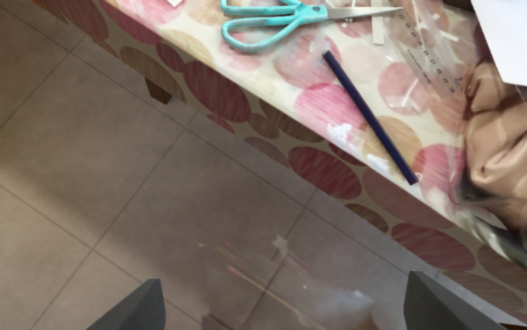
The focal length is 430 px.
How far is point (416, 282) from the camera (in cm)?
10.2
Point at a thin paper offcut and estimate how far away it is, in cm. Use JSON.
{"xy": [379, 28], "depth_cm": 39.3}
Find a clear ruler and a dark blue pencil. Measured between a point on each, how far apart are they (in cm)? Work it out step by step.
Clear ruler: at (436, 89), depth ≈ 38.1 cm
Dark blue pencil: at (377, 125), depth ≈ 36.0 cm
Difference across the image ≈ 6.6 cm
Depth difference = 38.1 − 36.0 = 2.1 cm
Distance = √(difference across the image² + depth difference²) = √(6.6² + 2.1²) = 6.9 cm
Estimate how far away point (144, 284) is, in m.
0.11
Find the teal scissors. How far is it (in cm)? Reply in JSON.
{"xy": [300, 12], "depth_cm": 37.9}
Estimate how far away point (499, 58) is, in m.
0.34
